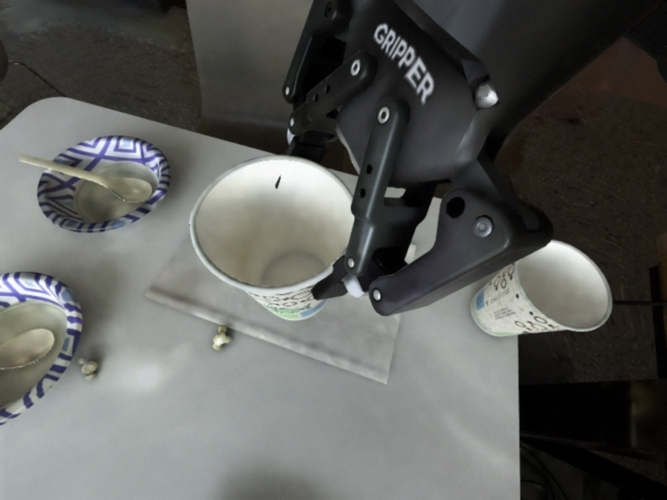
**Quick one: depth of the spoon at 42,344? Reply in plain English.**
The range from the camera to the spoon at 42,344 is 310mm.

**Quick one: depth of the paper cup at 290,243? Reply in plain English.**
The range from the camera to the paper cup at 290,243 is 248mm.

**Quick one: depth of pixel 117,330? Reply in plain English.**
The range from the camera to pixel 117,330 is 325mm.

**Quick one: depth of pixel 93,214? Reply in plain English.**
The range from the camera to pixel 93,214 is 383mm.

**Quick one: depth of pixel 57,366? Reply in plain English.**
The range from the camera to pixel 57,366 is 273mm.

